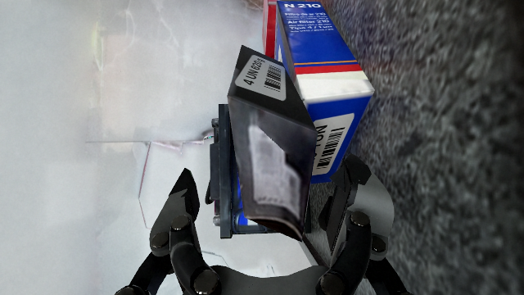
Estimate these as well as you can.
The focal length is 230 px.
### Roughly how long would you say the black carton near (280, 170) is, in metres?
0.168 metres

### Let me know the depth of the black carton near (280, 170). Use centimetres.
14.6 centimetres

